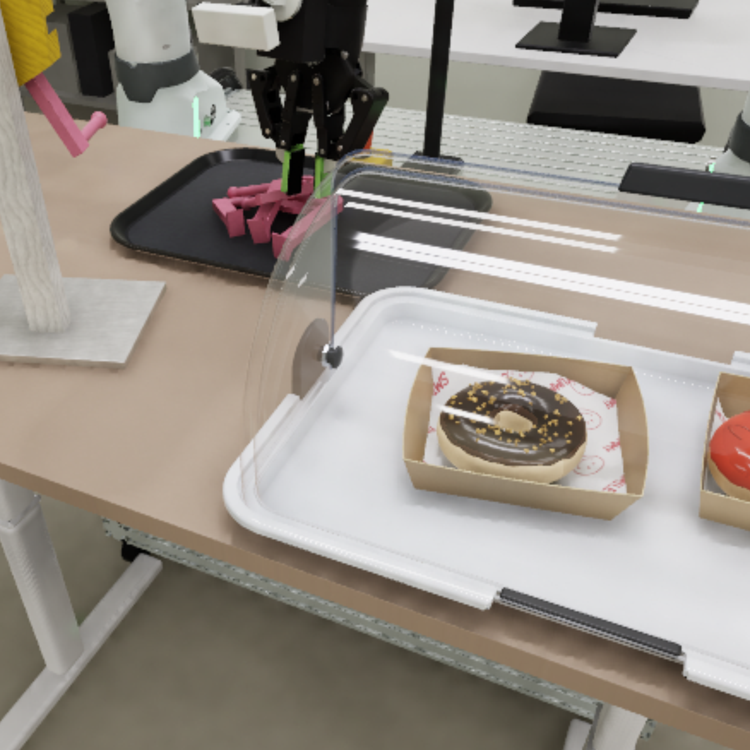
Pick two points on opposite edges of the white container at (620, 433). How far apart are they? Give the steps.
Physical span ≈ 24.3 cm
Edges: (556, 622), (710, 171)
Apparent span = √((710 − 556)² + (622 − 171)²) = 477 px
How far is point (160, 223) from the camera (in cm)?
86.3
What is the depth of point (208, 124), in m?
1.287
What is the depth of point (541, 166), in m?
1.252
